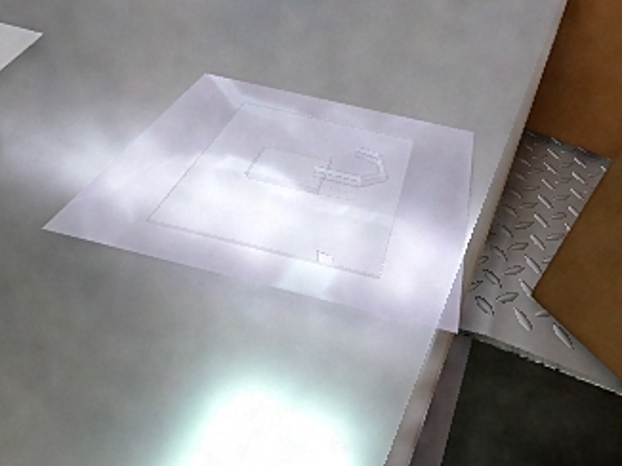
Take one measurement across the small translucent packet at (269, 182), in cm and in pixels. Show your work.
True size ≈ 6.5 cm
Edges: (126, 147), (465, 232)
Size in the image = √((465 − 126)² + (232 − 147)²) = 349 px
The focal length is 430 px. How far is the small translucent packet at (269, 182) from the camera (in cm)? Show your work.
Distance = focal length × true size ÷ size in the image = 430 × 6.5 ÷ 349 = 8.0 cm
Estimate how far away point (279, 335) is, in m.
0.06
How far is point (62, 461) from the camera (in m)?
0.05
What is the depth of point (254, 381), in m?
0.06
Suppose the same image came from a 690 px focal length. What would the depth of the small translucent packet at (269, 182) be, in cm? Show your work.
Distance = focal length × true size ÷ size in the image = 690 × 6.5 ÷ 349 = 12.9 cm
